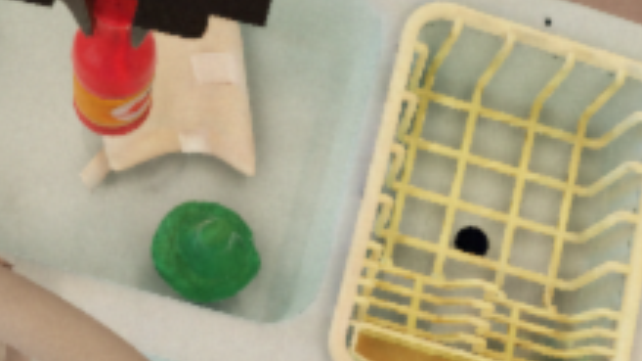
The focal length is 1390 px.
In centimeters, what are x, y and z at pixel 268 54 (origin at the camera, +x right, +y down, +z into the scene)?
(-2.6, -6.3, 69.5)

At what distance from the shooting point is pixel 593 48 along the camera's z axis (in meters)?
0.652

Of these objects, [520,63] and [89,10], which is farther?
[520,63]

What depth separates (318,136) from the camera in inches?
26.92

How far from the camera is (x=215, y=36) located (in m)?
0.673

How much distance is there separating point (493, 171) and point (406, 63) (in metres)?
0.090

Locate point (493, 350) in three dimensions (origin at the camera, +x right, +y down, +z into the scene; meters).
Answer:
(0.083, 0.082, 0.665)

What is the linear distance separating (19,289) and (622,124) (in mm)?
353

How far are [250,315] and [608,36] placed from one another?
217 mm

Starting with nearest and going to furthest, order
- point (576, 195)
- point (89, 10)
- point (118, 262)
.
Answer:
point (89, 10) → point (118, 262) → point (576, 195)

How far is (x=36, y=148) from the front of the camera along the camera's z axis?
26.07 inches

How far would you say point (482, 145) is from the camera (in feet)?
2.278

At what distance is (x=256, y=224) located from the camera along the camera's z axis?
0.669 m

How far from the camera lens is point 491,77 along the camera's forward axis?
0.680 m

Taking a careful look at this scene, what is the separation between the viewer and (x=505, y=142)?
0.697 meters

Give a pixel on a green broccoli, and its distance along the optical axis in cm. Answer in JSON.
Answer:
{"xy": [203, 233], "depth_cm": 61.2}

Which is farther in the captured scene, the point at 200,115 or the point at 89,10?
the point at 200,115

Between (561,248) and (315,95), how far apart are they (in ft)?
0.469
